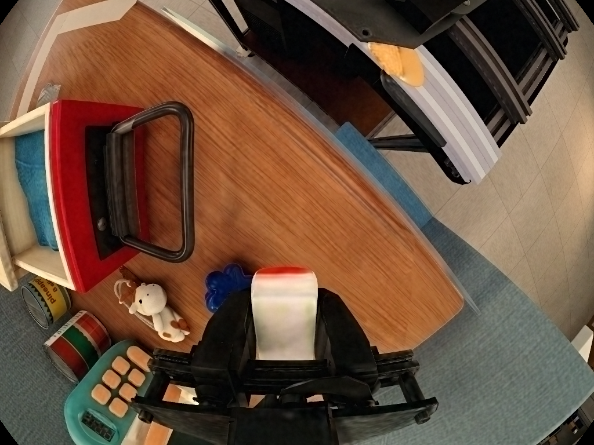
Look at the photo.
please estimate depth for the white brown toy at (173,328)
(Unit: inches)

approx. 7.5 inches

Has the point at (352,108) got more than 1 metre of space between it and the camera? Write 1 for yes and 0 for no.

0

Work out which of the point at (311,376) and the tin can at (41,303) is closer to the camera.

the point at (311,376)

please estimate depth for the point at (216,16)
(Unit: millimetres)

approx. 646 millimetres

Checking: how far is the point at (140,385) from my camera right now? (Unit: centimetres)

approx. 17.7 centimetres

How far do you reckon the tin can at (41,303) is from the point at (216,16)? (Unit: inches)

approx. 38.6 inches

